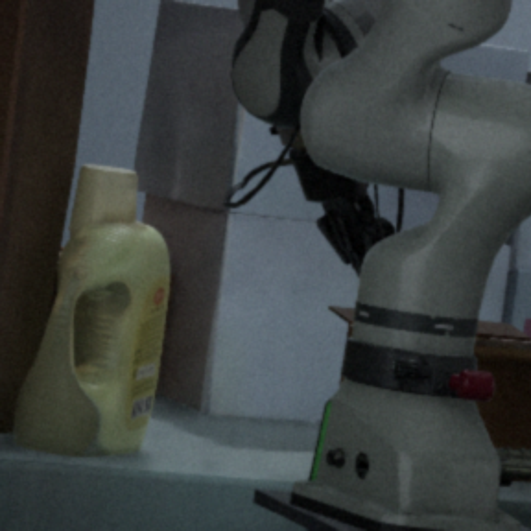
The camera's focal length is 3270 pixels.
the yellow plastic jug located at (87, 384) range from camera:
3.05 m
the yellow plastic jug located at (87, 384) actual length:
0.23 m
